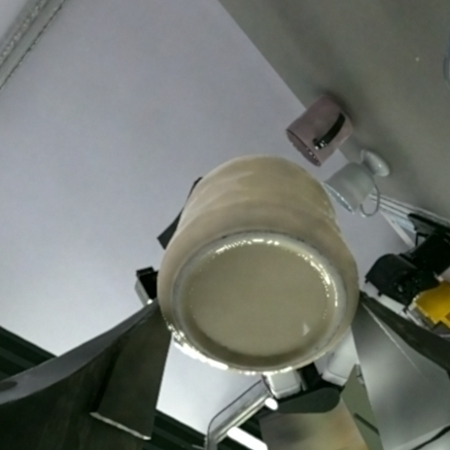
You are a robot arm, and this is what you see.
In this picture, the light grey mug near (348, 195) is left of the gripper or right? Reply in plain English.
I'd say right.
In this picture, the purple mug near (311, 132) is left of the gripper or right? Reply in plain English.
I'd say right.
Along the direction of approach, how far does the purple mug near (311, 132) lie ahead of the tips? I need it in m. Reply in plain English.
It's 0.378 metres.
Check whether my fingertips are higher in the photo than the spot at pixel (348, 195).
Nope.
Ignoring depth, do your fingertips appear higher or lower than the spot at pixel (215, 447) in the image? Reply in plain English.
In the image, the fingertips appear higher than the spot at pixel (215, 447).
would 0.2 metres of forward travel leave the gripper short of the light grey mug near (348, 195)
Yep
